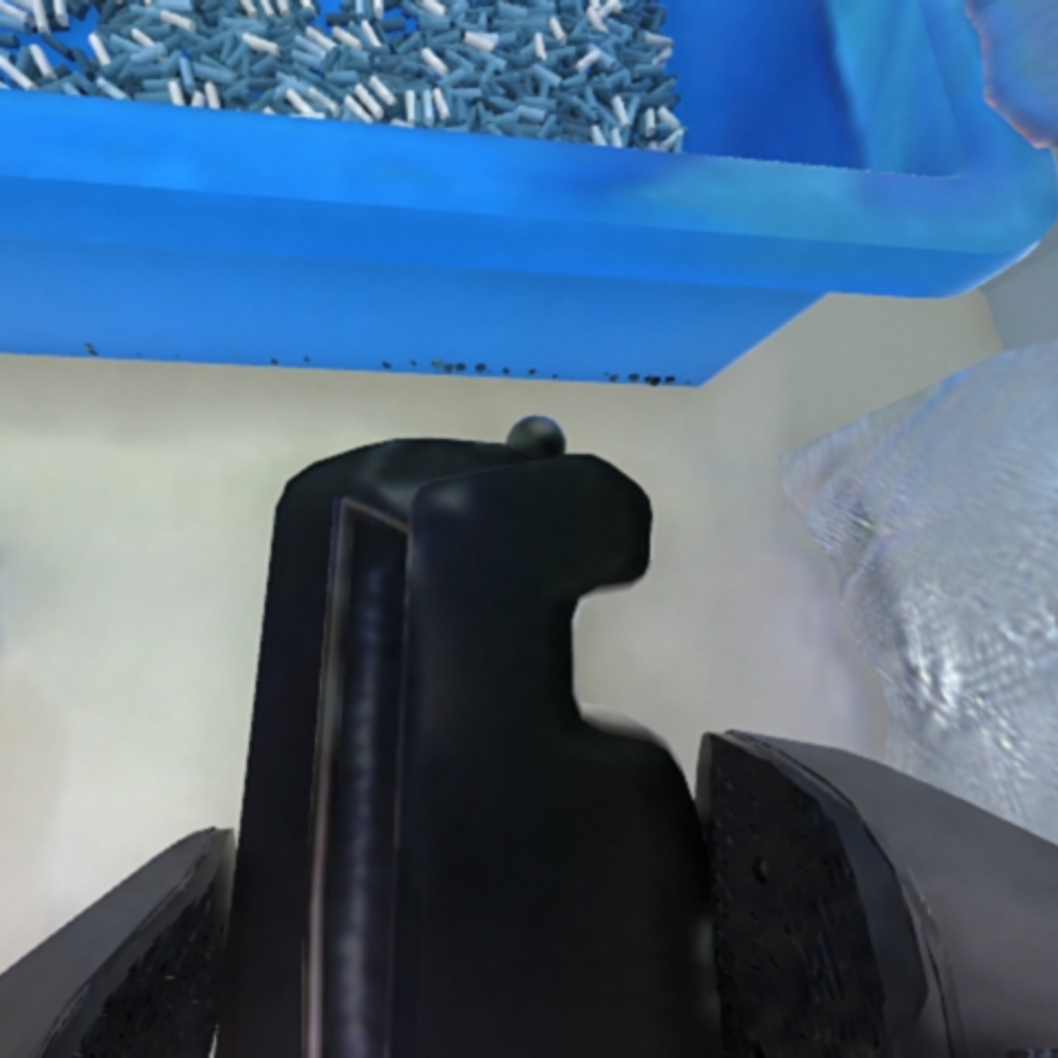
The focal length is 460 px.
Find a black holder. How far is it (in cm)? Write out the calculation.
Pixel: (415, 583)
Endpoints: (249, 736), (660, 736)
Span in the image = 660 - 249 = 411 px
True span ≈ 5.5 cm
Distance = focal length * true span / span in the image = 460 * 5.5 / 411 = 6.2 cm
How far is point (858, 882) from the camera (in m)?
0.033
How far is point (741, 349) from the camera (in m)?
0.101
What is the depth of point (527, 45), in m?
0.132
